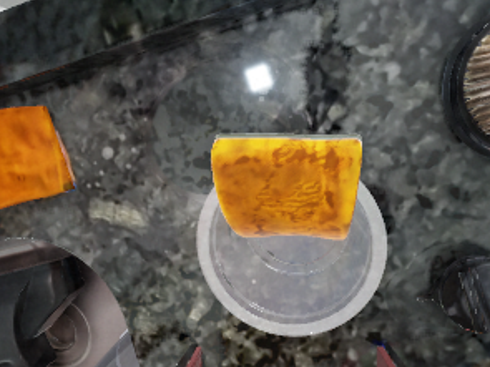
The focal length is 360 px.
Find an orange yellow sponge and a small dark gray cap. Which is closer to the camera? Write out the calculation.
Orange yellow sponge: at (268, 166), depth ≈ 18.3 cm
Small dark gray cap: at (477, 296), depth ≈ 22.9 cm
Comparison: 18.3 < 22.9
Closer: orange yellow sponge
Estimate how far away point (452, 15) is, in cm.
22.9
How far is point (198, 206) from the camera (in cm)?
27.0
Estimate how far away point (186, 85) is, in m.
0.259
